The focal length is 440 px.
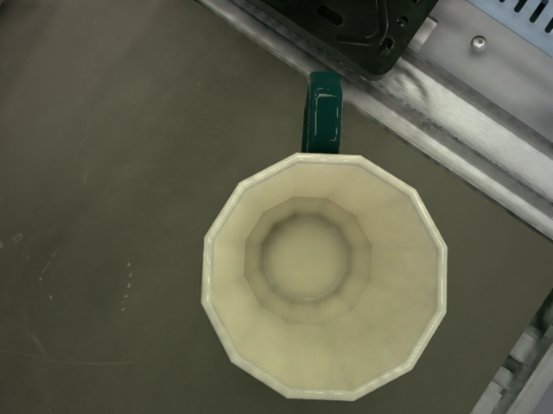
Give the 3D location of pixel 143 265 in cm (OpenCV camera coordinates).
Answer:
(-7.9, 3.4, 25.9)

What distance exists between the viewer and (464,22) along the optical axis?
0.872 feet

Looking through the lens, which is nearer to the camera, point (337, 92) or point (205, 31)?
point (337, 92)

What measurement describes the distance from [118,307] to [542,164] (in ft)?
0.865

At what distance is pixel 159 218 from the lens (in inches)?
10.28

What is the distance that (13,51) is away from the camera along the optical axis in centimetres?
26.7

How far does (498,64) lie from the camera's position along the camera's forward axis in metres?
0.264

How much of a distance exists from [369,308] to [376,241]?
0.108 feet

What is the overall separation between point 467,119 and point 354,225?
9.9 centimetres

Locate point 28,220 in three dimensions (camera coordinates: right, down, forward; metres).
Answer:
(-0.147, 0.008, 0.261)

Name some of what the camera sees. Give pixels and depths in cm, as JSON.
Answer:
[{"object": "dark green mug", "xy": [365, 248], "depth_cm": 23.6}]

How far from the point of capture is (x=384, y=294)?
19.8 cm

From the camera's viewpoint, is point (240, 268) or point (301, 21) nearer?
point (240, 268)

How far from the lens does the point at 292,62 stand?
0.266m

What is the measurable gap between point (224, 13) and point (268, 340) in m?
0.195

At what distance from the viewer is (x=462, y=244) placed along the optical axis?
260 millimetres

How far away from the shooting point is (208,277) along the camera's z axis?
0.147m

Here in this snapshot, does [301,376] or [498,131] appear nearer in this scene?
[301,376]
